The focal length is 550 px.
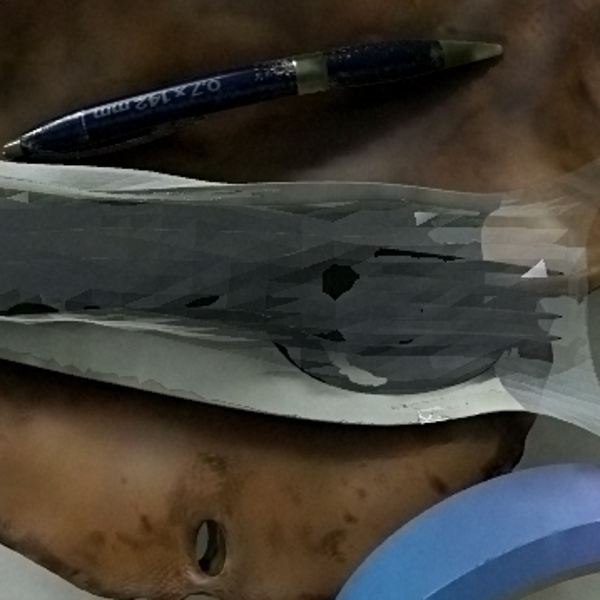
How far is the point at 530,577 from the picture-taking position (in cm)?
7.5

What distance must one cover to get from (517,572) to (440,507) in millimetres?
24

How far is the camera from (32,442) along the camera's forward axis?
0.119 metres

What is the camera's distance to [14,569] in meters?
0.166

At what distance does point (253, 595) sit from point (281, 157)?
111mm

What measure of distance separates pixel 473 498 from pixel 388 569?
2.1 centimetres

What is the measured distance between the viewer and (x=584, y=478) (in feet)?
0.296

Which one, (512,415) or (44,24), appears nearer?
(512,415)

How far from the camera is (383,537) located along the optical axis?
116 mm

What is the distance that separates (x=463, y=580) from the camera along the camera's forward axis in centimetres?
7.5

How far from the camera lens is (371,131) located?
144 millimetres

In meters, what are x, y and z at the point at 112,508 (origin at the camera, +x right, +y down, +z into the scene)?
(-0.043, 0.047, 0.114)

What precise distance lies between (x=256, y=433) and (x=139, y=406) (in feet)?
0.094

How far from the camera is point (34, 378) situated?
0.411 ft

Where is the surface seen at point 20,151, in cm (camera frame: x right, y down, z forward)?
(-7.6, -4.1, 13.4)
